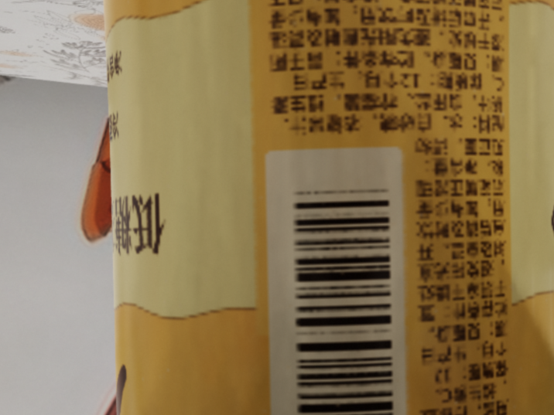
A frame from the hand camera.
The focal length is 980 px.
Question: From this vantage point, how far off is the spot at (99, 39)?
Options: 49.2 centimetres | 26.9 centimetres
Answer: 49.2 centimetres

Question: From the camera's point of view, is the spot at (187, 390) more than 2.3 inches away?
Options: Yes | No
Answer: Yes

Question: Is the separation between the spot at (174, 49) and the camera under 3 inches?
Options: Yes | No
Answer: No

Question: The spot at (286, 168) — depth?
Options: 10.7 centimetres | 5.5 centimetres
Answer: 10.7 centimetres

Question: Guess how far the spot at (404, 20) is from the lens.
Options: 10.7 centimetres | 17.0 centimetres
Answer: 10.7 centimetres

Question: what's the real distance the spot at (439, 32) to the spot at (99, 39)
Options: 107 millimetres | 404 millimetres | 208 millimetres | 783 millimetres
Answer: 404 millimetres

